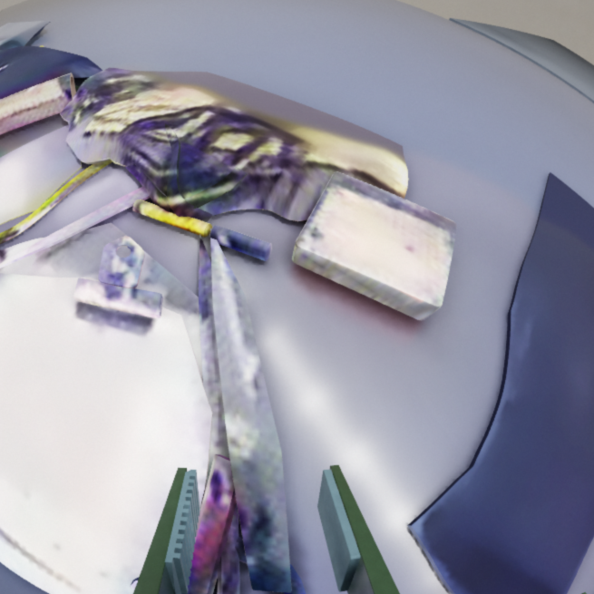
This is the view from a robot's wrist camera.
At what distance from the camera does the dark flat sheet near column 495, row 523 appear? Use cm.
16.1 centimetres.

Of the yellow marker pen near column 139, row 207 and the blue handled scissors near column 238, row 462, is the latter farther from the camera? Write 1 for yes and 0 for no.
0

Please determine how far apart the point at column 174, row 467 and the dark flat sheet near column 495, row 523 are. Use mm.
194 millimetres.

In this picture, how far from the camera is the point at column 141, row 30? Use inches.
22.1 inches.

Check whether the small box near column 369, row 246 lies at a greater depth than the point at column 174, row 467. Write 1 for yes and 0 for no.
1

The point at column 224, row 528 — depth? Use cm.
14.7 centimetres.

